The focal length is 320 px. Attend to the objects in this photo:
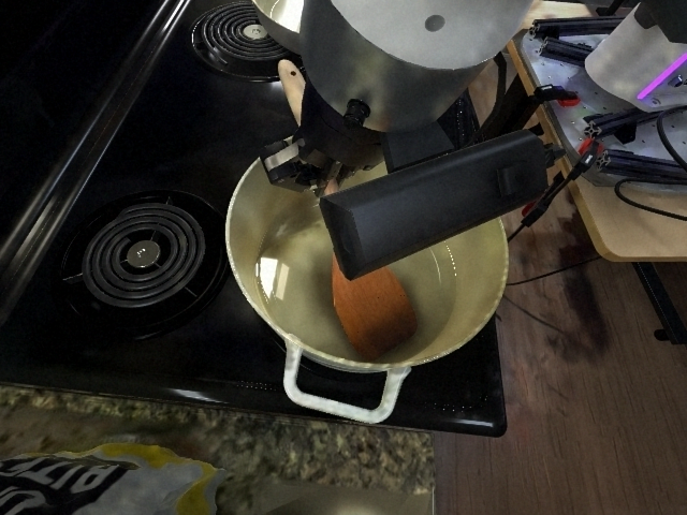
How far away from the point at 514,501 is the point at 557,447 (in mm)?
254

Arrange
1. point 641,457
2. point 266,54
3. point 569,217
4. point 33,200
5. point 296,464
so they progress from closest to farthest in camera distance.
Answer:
point 296,464 < point 33,200 < point 266,54 < point 641,457 < point 569,217

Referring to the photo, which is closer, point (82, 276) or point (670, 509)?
point (82, 276)

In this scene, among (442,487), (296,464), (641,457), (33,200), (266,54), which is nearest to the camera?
(296,464)

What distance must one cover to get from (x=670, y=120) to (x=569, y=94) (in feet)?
0.680

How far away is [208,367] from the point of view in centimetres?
32.7

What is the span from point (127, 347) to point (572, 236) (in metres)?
1.860

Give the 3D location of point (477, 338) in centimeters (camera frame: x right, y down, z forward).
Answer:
(15.4, 9.3, 36.5)

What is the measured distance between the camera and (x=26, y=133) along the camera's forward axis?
0.392m

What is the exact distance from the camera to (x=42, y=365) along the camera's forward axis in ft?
1.014

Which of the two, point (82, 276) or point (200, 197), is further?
point (200, 197)

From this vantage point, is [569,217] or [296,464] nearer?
[296,464]

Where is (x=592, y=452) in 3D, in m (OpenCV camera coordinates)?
(0.903, 0.708, 1.156)

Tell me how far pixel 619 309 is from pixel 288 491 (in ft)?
5.561

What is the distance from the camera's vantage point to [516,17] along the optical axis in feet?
0.360

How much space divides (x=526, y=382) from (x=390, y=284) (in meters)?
1.212

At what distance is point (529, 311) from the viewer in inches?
54.33

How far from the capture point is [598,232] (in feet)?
1.568

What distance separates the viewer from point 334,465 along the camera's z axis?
0.343 m

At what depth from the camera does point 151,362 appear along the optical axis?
1.064 feet

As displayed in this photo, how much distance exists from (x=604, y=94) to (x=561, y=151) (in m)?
0.593

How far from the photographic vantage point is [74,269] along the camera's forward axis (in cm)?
36.6

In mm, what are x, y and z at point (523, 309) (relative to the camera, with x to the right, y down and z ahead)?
(781, 226, 1382)
